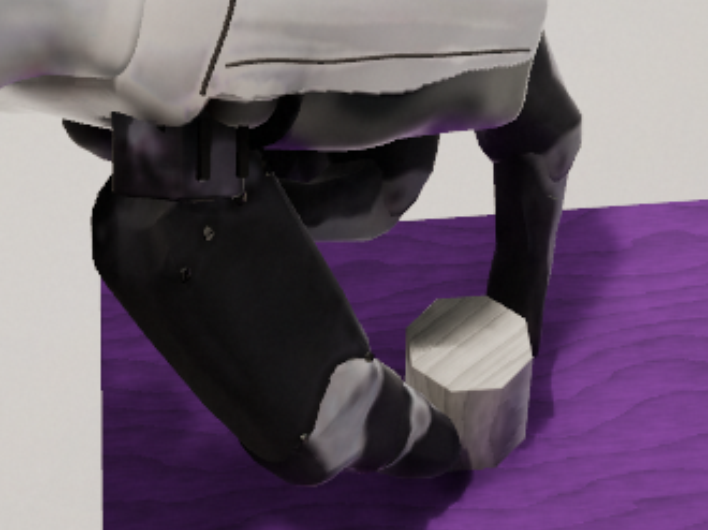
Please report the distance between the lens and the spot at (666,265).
It's about 41 cm away.
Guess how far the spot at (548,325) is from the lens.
It's 40 cm away.
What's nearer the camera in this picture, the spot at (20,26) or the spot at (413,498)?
That would be the spot at (20,26).
